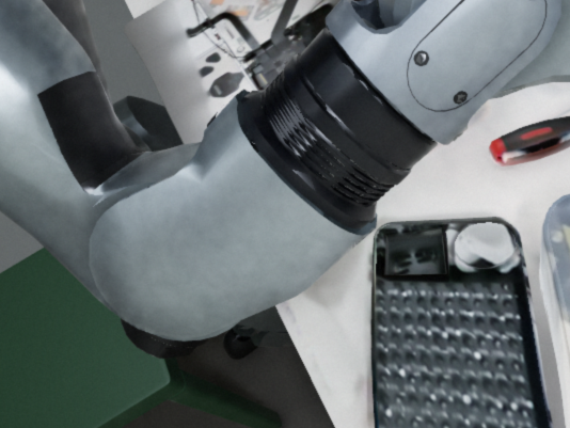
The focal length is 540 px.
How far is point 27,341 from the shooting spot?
0.826 meters

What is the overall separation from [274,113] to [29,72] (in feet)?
0.273

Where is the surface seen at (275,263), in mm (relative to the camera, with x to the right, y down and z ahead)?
(-3, 16, 181)

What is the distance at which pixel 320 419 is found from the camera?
108.6 cm

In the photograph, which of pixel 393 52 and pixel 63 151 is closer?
pixel 393 52

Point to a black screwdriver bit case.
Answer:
[438, 282]

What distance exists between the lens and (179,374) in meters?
0.759

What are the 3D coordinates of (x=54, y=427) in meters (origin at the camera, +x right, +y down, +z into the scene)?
(-0.299, 0.279, 0.746)

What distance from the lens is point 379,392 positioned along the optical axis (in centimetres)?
32.3

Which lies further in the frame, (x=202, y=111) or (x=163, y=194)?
(x=202, y=111)

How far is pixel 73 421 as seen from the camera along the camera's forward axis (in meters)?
0.741

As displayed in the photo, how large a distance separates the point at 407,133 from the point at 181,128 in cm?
38.5

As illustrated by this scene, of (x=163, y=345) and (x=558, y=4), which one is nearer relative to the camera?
(x=558, y=4)

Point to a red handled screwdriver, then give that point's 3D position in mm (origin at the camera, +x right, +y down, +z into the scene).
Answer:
(501,149), at (158, -47, 380)

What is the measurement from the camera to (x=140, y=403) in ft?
2.387

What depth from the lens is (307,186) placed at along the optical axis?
0.168 m

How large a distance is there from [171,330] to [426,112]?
0.123 metres

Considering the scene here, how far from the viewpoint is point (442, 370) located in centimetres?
31.8

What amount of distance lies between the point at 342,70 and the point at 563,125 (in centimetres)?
28.4
